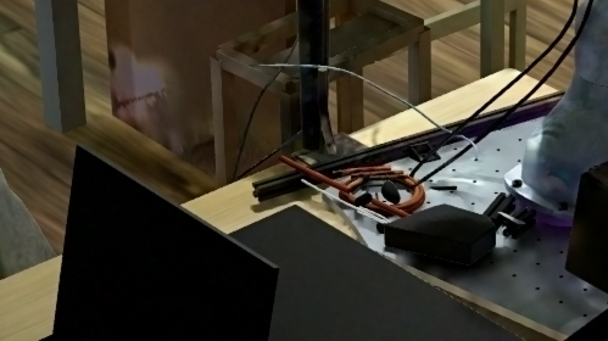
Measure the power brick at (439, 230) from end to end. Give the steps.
Real span: about 12.6 cm
Edges: (395, 220), (495, 243)
Span in pixels = sqrt((495 - 395)^2 + (243 - 220)^2) = 103 px
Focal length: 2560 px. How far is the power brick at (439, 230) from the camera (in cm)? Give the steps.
Depth = focal length * real span / span in pixels = 2560 * 12.6 / 103 = 313.2 cm
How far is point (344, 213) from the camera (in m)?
3.23
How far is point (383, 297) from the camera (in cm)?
290.9
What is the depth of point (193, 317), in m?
2.77
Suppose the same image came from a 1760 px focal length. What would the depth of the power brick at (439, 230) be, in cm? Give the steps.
Depth = focal length * real span / span in pixels = 1760 * 12.6 / 103 = 215.3 cm
